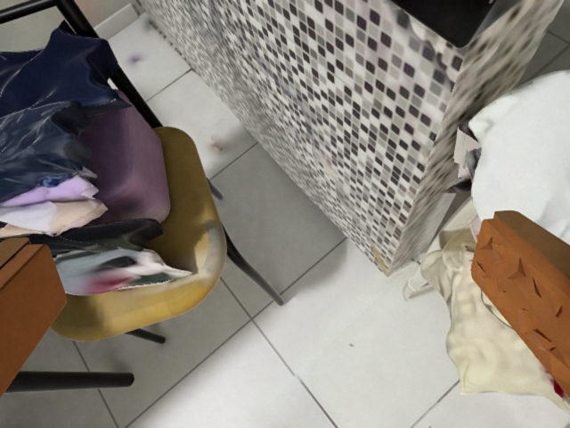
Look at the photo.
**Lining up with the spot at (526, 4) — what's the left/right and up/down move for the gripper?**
Right by 0.236 meters / up by 0.050 meters

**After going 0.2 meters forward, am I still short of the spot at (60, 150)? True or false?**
True

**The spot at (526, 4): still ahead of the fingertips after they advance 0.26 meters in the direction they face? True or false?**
True

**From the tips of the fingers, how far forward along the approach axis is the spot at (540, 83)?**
Approx. 0.332 meters

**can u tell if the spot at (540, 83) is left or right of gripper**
Right

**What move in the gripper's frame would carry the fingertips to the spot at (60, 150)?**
Left by 0.227 meters / down by 0.090 meters / forward by 0.369 meters

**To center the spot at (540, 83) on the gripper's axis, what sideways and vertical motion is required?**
Right by 0.275 meters / down by 0.018 meters

